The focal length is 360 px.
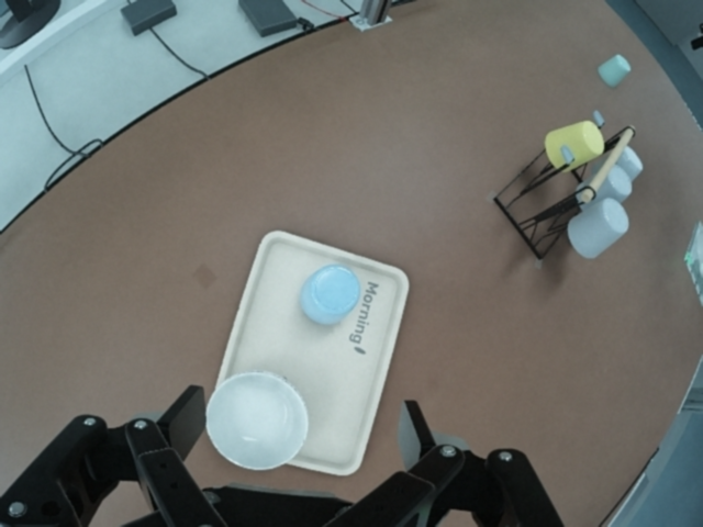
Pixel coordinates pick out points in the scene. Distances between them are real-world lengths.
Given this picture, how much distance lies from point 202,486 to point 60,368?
269 millimetres

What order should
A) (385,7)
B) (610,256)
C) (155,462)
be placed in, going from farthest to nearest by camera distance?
1. (610,256)
2. (385,7)
3. (155,462)

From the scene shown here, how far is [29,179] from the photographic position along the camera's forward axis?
42.9cm

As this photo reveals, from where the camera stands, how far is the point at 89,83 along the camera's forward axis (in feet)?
1.58

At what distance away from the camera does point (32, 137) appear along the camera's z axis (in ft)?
1.45

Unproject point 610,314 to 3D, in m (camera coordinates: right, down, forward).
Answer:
(0.515, 0.102, 0.576)

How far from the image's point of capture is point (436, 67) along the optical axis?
1.998ft

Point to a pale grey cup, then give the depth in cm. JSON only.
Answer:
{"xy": [587, 239], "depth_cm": 45.0}

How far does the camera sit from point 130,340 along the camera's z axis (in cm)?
41.8

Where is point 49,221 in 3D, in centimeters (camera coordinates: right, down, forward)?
(-47.7, -6.7, 42.0)

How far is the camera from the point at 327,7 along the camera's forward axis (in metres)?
0.61

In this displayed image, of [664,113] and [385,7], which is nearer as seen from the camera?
[385,7]

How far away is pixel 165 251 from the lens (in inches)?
17.78

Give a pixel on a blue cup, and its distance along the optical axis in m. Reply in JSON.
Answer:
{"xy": [321, 301], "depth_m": 0.396}

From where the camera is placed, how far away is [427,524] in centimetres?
9.2

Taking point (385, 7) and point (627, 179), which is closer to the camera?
point (627, 179)

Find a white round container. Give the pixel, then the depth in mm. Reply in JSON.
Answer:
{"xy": [264, 402], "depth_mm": 420}

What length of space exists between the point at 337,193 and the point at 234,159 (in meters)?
0.16

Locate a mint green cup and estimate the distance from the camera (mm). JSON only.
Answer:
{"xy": [621, 67], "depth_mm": 677}

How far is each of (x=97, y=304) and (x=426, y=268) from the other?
48.7 cm

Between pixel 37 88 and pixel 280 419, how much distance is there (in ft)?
2.54

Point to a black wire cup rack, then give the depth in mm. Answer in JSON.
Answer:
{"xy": [598, 179], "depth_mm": 398}
